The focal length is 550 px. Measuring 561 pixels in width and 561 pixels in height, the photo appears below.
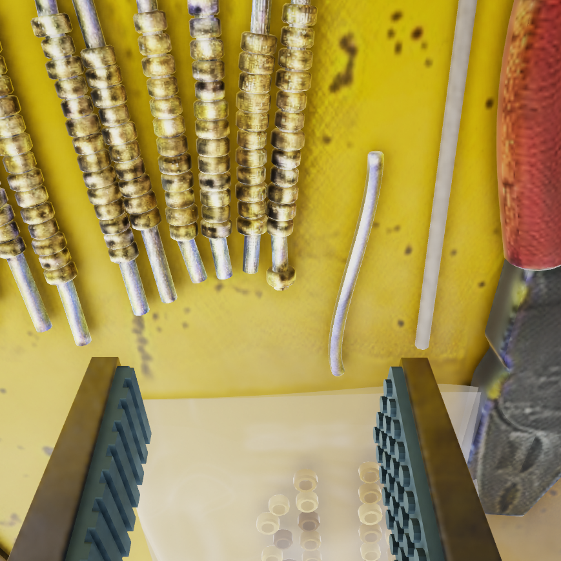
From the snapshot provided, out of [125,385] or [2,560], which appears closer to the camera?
[125,385]

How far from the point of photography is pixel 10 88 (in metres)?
0.106

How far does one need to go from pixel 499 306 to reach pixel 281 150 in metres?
0.064

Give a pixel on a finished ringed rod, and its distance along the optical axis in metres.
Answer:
(219, 207), 0.117 metres

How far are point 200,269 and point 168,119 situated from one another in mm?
34

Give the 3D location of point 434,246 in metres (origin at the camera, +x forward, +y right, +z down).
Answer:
(0.124, 0.035, -0.008)

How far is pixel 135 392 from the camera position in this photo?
0.099 metres

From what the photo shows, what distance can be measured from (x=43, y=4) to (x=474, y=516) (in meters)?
0.112

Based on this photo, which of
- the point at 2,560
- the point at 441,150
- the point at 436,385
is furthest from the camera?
the point at 2,560

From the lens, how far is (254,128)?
108 millimetres

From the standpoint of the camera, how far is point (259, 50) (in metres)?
0.101

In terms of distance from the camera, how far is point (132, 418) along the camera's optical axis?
97mm

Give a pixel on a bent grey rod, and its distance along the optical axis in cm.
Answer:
[335,364], 13.8 cm

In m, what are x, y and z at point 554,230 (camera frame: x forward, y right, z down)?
(0.111, 0.055, -0.010)

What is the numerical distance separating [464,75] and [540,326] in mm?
58

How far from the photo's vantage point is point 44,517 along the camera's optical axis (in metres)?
0.077

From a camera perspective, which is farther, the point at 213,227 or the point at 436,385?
the point at 213,227

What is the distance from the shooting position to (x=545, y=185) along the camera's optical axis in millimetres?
106

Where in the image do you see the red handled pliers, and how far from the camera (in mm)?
(550, 316), 123 mm

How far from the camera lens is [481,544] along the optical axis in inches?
2.98
